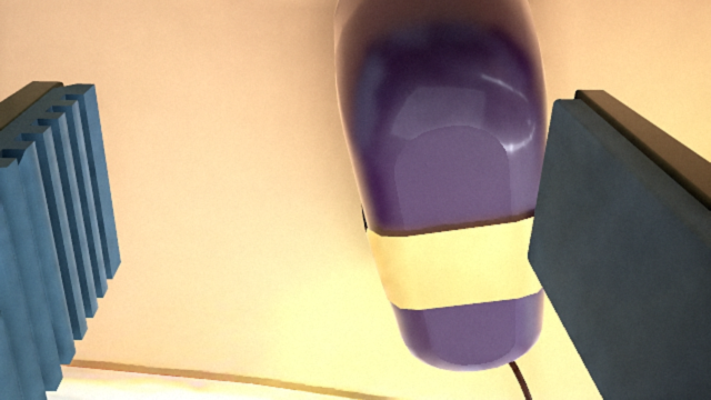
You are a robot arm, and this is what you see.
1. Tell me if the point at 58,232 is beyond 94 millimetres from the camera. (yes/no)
No.
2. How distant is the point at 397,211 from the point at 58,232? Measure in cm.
5.9 centimetres.
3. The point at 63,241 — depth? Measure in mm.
67 millimetres.
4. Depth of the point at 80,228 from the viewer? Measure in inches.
2.8 inches.
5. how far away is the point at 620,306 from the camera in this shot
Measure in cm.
6.2 centimetres.
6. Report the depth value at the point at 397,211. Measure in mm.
112 millimetres.
